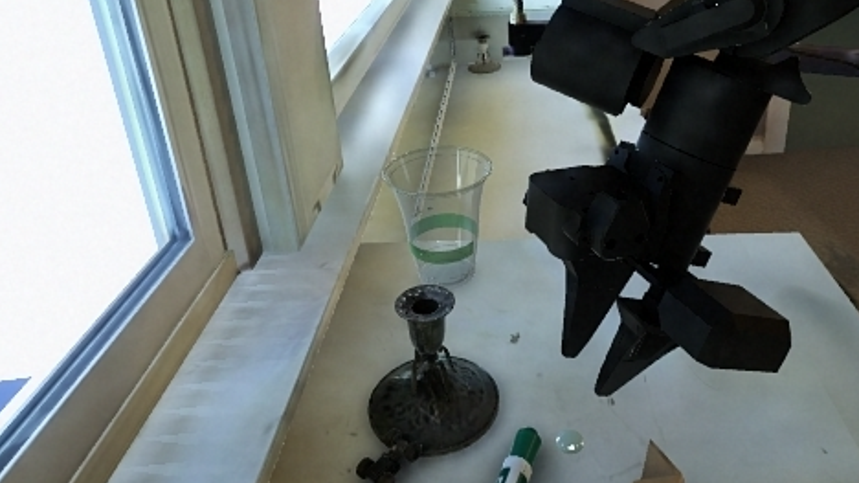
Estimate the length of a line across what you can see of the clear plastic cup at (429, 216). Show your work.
Actual size ≈ 12.2 cm
Edge pixels: (420, 277), (441, 145)
Size in pixels = √((441 − 420)² + (277 − 145)²) = 134 px
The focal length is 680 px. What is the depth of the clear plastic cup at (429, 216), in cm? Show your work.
Depth = focal length × actual size / size in pixels = 680 × 12.2 / 134 = 61.9 cm
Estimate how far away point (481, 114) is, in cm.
157.8
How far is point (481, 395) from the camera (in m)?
0.485
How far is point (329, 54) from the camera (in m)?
0.899
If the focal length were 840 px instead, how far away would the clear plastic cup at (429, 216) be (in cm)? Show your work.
Depth = focal length × actual size / size in pixels = 840 × 12.2 / 134 = 76.5 cm
